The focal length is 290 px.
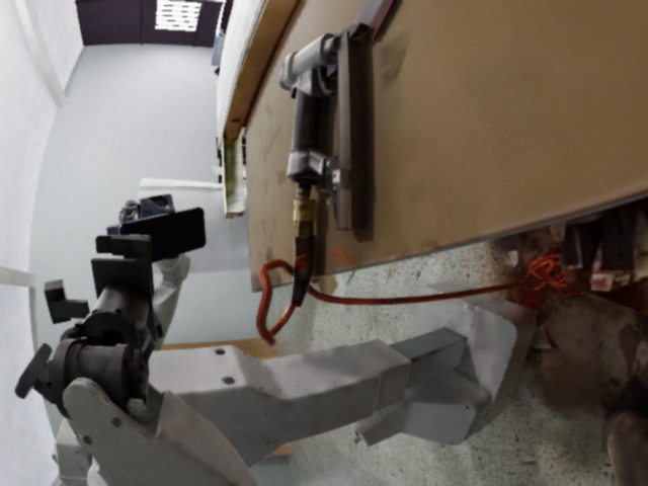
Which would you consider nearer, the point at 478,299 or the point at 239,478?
the point at 239,478

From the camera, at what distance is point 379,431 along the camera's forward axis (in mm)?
811

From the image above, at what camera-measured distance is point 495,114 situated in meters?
0.134

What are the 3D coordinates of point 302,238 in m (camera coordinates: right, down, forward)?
(-0.025, -0.005, 0.322)

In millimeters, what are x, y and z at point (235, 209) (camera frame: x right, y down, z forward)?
(-223, -86, 696)

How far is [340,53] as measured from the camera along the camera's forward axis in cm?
24.6

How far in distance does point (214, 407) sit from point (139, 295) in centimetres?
36.5

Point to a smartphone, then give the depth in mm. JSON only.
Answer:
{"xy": [177, 228], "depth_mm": 471}

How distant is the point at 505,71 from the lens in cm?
12.2

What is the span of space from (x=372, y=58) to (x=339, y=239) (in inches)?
7.41

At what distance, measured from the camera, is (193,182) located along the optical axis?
6.711 ft

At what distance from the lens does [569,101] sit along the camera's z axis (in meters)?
0.092

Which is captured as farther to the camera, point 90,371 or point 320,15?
point 320,15

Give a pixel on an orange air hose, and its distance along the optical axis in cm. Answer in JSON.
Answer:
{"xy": [498, 288], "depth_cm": 41.2}

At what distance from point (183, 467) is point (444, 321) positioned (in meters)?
1.056

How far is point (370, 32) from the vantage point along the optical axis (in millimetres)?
225

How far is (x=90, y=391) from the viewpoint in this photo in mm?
115

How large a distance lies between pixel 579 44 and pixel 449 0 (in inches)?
4.38

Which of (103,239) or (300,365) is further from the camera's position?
(300,365)
